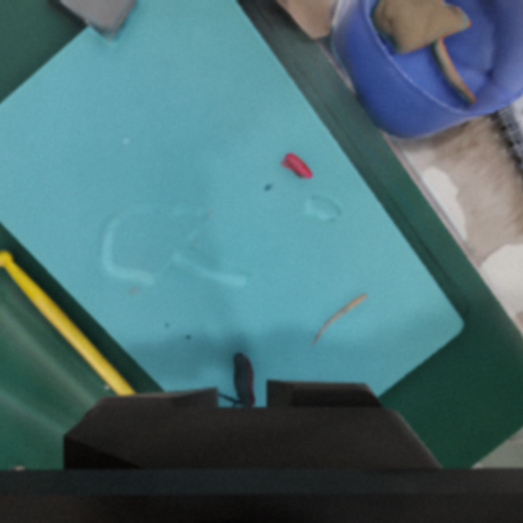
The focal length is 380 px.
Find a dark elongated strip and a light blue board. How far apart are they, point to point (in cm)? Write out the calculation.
Dark elongated strip: at (241, 384), depth ≈ 17.4 cm
Light blue board: at (162, 180), depth ≈ 16.0 cm
Offset across the image ≈ 9.7 cm
Depth offset = 17.4 - 16.0 = 1.4 cm
Distance = √(offset across the image² + depth offset²) = √(9.7² + 1.4²) = 9.8 cm
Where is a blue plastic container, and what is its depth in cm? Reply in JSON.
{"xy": [430, 102], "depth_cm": 14.9}
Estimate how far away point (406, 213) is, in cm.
18.2
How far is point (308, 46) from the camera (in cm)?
16.5
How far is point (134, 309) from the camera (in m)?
0.168
